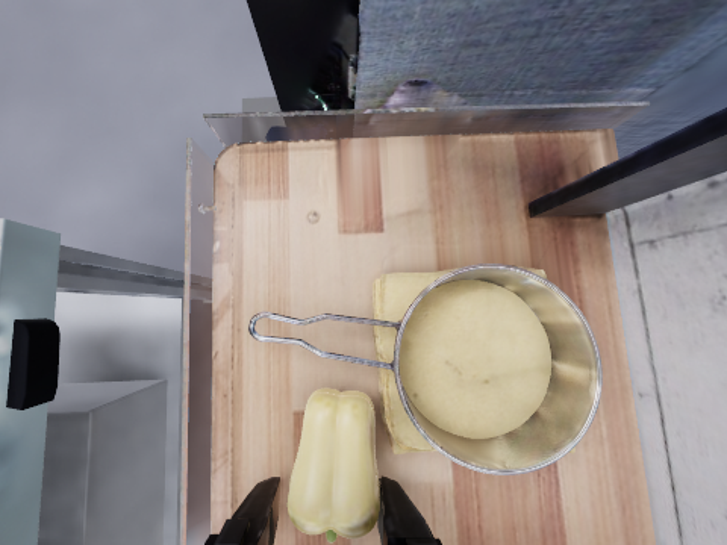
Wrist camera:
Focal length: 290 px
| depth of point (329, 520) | 12 cm |
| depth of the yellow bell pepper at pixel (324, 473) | 13 cm |
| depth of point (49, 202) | 68 cm |
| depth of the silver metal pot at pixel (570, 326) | 16 cm |
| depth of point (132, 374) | 47 cm |
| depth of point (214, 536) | 11 cm |
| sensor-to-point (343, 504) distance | 12 cm |
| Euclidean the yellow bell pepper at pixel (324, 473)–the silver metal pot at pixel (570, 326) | 14 cm |
